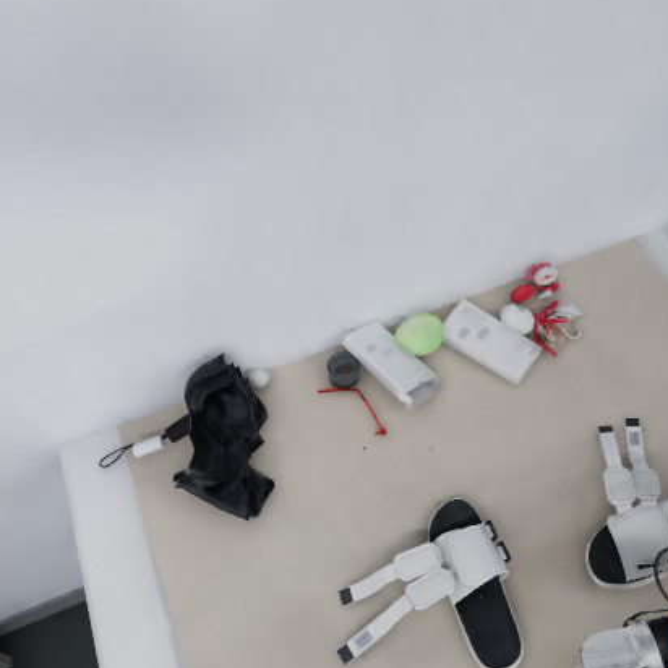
**i need the depth for the white sandal at (453, 550)**
102 centimetres

**Of the two, the black umbrella at (211, 428) and point (245, 114), which is closest to the camera?**
point (245, 114)

**Is the white flat box at (506, 359) nearer than 60 centimetres to the camera or not? Write 1 for yes and 0 for no.**
0

**Which is closer to where the photo was taken from, point (106, 127) or the light green ball at (417, 329)?**
point (106, 127)

**Range to the white open box at (388, 363)?**
122 centimetres

**How far is point (29, 612) from where the picture was taken?**
173 centimetres

**Please determine how far apart the light green ball at (417, 329) and the white open box at (388, 363) are.**
10 centimetres

**Between the white sandal at (453, 550) and point (605, 206), how far is it?**
77 centimetres

